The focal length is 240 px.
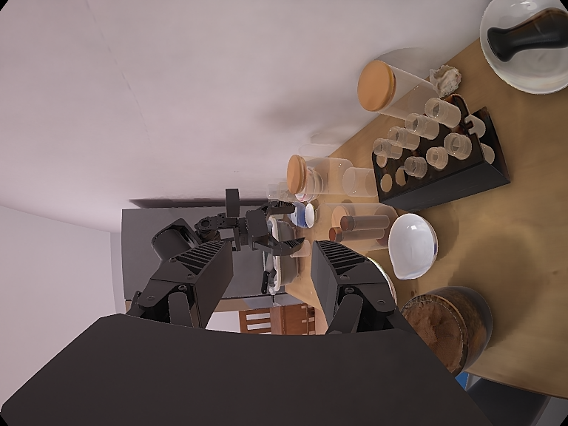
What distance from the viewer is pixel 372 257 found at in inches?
21.25

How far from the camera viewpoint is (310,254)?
907 millimetres

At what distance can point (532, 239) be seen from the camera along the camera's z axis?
0.609ft

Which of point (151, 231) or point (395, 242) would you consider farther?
point (151, 231)

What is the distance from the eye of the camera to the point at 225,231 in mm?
1238

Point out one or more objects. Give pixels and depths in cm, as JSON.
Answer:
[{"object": "small white spouted bowl", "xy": [416, 232], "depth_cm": 39.7}, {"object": "black test tube rack", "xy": [488, 177], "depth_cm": 22.5}, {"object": "black pestle", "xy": [492, 38], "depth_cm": 14.9}]

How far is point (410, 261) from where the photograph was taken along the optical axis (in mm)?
405

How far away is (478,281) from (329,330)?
1.152 ft

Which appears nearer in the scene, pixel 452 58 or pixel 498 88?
pixel 498 88

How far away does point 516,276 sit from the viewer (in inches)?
8.03

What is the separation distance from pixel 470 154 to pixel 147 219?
1315mm

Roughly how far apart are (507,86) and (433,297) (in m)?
0.314

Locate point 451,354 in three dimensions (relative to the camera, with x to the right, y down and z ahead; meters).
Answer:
(0.223, 0.189, 0.226)

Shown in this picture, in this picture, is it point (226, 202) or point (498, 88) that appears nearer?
point (498, 88)

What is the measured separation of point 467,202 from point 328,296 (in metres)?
0.325

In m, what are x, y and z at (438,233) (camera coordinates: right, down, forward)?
(0.265, 0.035, 0.351)

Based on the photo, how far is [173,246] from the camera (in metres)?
0.480

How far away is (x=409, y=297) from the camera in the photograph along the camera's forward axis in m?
0.413
